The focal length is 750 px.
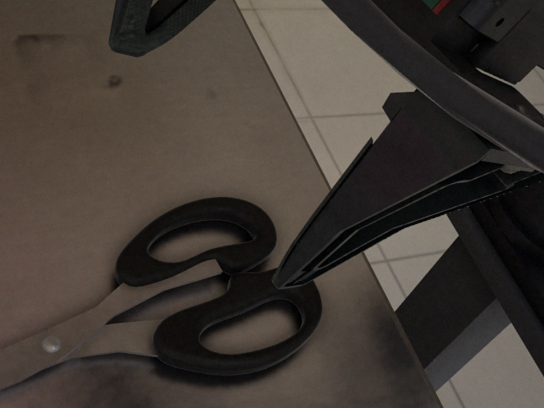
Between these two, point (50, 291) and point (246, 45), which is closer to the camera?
point (50, 291)

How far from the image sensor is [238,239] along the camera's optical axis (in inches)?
13.97

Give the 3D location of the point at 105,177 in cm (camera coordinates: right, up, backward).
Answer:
(-7.8, 1.2, -35.3)

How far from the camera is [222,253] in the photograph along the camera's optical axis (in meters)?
0.33

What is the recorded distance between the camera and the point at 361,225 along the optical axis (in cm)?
19.2

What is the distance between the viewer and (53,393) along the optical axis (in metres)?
0.28

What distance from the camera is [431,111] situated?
15.8cm

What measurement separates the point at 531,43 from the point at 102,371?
20.0 centimetres

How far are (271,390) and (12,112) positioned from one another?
180mm

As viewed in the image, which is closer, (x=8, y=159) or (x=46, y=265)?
(x=46, y=265)

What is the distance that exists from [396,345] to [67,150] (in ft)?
0.58

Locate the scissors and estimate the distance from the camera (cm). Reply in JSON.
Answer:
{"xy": [150, 272], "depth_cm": 31.6}

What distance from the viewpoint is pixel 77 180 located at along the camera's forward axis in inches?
13.65

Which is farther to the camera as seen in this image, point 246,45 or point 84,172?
point 246,45

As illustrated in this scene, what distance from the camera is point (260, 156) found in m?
0.39

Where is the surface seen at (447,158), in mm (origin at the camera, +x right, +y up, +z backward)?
(37, 9, -157)

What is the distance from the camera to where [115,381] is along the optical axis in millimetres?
293

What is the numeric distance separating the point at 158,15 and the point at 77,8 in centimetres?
18.6
